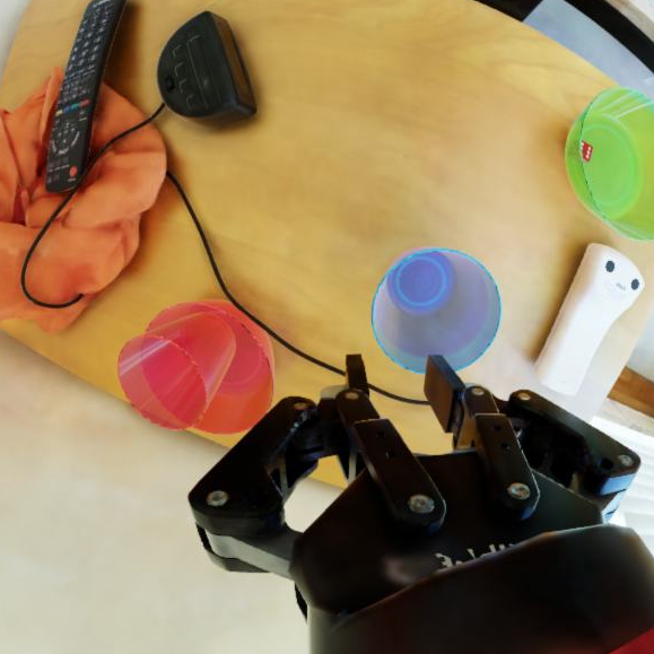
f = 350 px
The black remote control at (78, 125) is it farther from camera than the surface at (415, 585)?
yes
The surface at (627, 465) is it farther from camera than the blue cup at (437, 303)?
no
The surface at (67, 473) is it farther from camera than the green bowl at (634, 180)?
yes
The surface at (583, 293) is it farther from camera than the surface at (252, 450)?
yes
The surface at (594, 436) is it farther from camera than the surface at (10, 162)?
no
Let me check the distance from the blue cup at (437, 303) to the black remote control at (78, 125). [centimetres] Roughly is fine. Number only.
34
